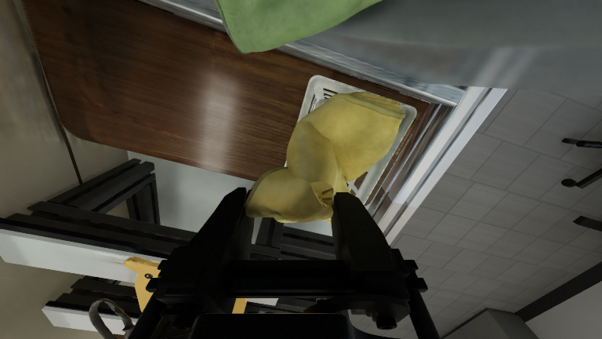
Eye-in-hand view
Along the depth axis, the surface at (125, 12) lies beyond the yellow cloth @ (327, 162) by 0.09 metres.
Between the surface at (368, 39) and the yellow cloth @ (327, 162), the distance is 0.07 metres.
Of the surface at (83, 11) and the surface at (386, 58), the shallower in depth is the surface at (386, 58).
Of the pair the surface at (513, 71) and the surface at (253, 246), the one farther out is the surface at (253, 246).
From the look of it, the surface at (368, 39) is 0.09 metres from the camera.
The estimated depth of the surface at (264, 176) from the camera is 0.09 metres.
